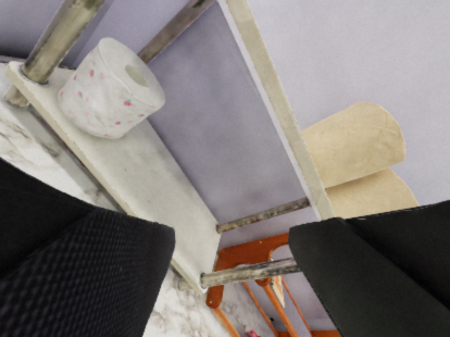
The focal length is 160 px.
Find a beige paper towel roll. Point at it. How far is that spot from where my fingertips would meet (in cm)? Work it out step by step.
Where the fingertips would meet: at (235, 224), depth ≈ 8.9 cm
Beige paper towel roll: at (373, 139), depth ≈ 20.7 cm
Ahead = object depth - fingertip depth = 20.7 - 8.9 = 11.8 cm
Right of the fingertips ≈ 18.9 cm
Down from the fingertips ≈ -7.1 cm
Total distance = √(ahead² + right² + down²) = √(11.8² + 18.9² + (-7.1)²) = 23.4 cm
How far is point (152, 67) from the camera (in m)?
0.37
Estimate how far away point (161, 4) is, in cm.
32.0
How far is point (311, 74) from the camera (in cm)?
32.1
